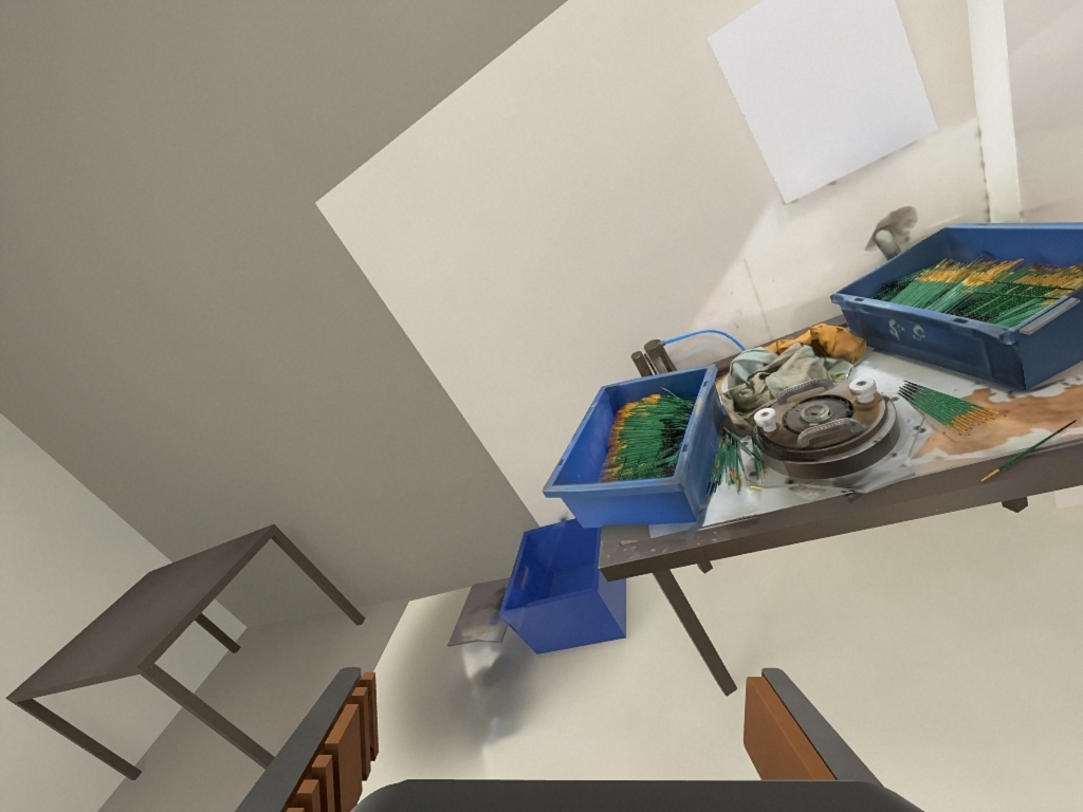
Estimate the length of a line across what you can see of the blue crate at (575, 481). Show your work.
Actual size: about 35.0 cm
Edges: (564, 450), (715, 442)
Size in the image = sqrt((715 - 564)^2 + (450 - 442)^2) = 151 px
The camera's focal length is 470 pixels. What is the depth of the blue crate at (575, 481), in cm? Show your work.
Depth = focal length * actual size / size in the image = 470 * 35.0 / 151 = 108.9 cm
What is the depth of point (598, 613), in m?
1.621
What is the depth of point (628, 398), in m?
1.304
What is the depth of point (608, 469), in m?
1.184
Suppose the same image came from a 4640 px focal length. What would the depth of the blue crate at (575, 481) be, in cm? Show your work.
Depth = focal length * actual size / size in the image = 4640 * 35.0 / 151 = 1075.5 cm
